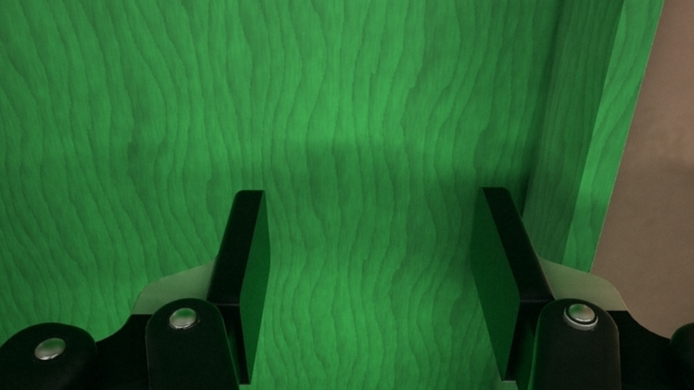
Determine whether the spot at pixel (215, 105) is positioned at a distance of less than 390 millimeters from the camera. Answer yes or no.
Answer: yes
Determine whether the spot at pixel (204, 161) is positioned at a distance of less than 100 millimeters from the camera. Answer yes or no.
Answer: no
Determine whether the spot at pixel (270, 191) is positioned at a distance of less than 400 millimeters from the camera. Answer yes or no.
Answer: yes
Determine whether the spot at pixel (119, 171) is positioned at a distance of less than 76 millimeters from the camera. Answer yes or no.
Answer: no
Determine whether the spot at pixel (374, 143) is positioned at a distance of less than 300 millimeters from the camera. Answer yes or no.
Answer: yes
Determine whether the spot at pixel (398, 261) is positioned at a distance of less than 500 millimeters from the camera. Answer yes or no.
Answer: yes
